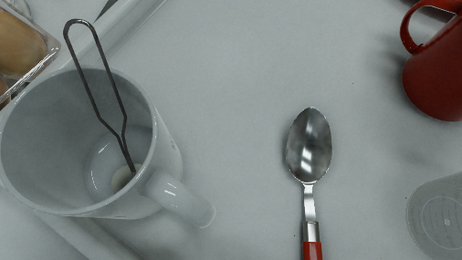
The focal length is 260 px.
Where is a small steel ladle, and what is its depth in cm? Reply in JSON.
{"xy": [123, 177], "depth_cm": 20.4}
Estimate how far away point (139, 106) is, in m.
0.179
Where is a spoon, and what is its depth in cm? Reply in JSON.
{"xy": [304, 140], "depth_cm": 22.8}
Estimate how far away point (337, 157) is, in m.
0.232
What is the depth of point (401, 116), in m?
0.245
